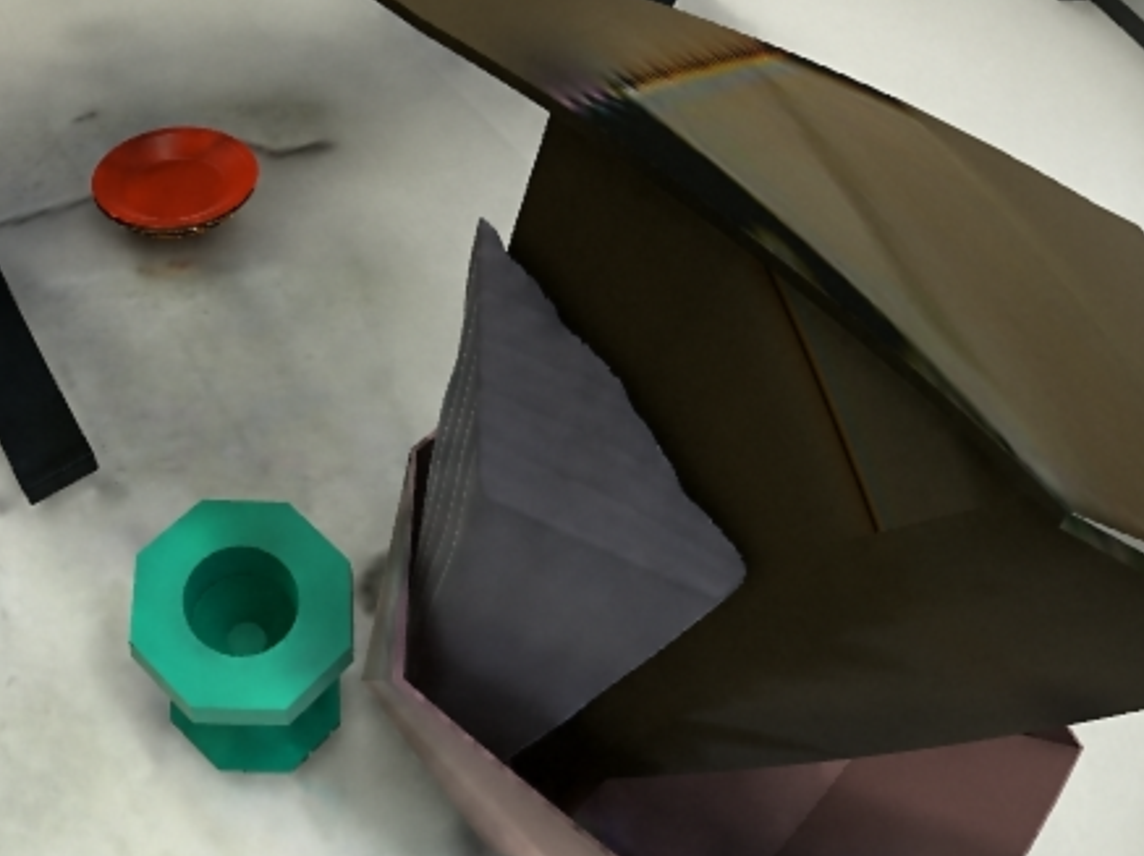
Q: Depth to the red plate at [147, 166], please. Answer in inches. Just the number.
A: 32.8
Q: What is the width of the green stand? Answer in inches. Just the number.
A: 4.8
